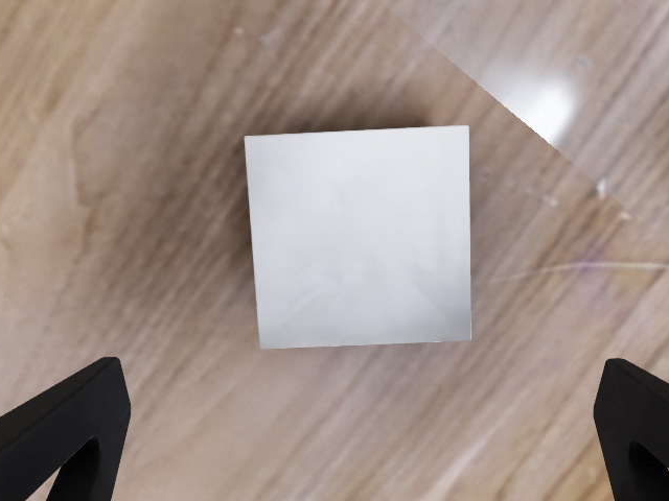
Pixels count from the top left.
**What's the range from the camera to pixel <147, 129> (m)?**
About 0.200 meters from the camera.

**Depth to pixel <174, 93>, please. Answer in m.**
The depth is 0.198 meters.

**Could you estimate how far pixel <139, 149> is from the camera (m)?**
The camera is 0.201 meters from pixel <139, 149>.

